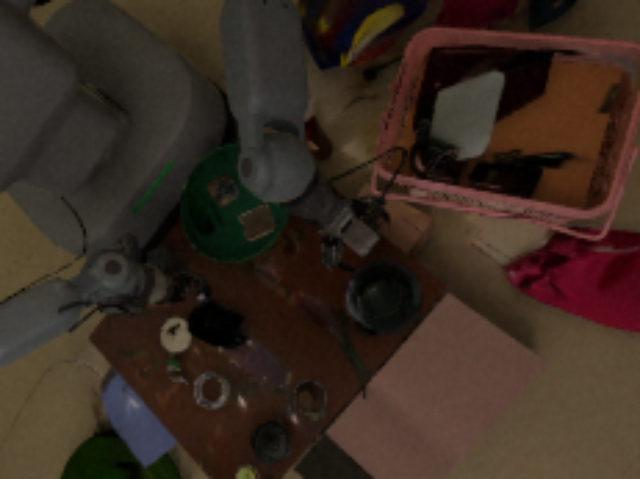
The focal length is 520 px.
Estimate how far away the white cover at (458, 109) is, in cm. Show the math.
Actual span ≈ 14.2 cm
Endpoints: (447, 154), (466, 80)
Apparent span = √((466 - 447)² + (154 - 80)²) = 76 px
Distance = focal length · actual span / apparent span = 520 · 14.2 / 76 = 97.2 cm
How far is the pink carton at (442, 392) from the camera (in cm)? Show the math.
Actual span ≈ 37.1 cm
Endpoints: (371, 473), (498, 329)
Apparent span = √((498 - 371)² + (473 - 329)²) = 192 px
Distance = focal length · actual span / apparent span = 520 · 37.1 / 192 = 100.5 cm
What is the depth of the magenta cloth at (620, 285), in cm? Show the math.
Actual span ≈ 19.6 cm
Endpoints: (612, 326), (631, 232)
Apparent span = √((631 - 612)² + (326 - 232)²) = 96 px
Distance = focal length · actual span / apparent span = 520 · 19.6 / 96 = 106.2 cm
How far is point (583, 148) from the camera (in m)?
0.957
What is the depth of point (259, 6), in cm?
65.9
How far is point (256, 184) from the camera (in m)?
0.682
